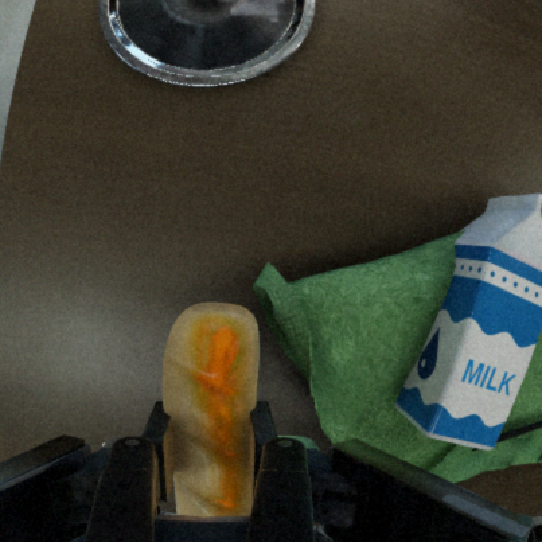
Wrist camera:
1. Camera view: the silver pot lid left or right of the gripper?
left
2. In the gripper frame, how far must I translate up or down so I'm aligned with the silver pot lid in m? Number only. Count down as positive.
-0.18
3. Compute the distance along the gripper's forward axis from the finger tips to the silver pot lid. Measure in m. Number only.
0.02
